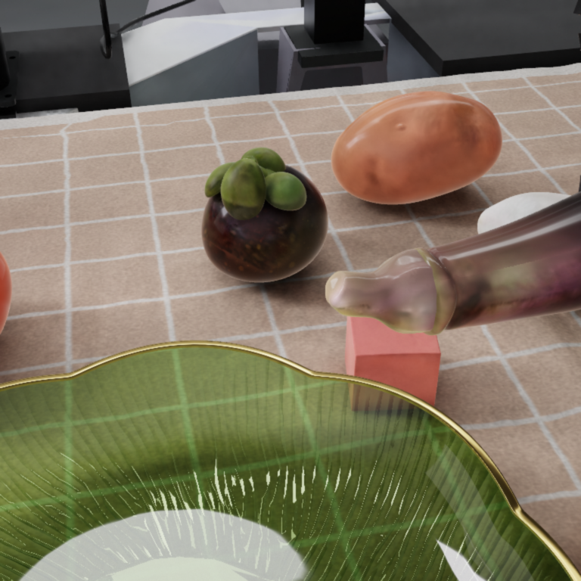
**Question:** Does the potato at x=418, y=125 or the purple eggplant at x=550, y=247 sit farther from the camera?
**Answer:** The potato

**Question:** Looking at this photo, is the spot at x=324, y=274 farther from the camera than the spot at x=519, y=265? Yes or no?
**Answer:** Yes

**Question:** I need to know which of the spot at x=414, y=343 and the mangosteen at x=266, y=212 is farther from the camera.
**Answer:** The mangosteen at x=266, y=212

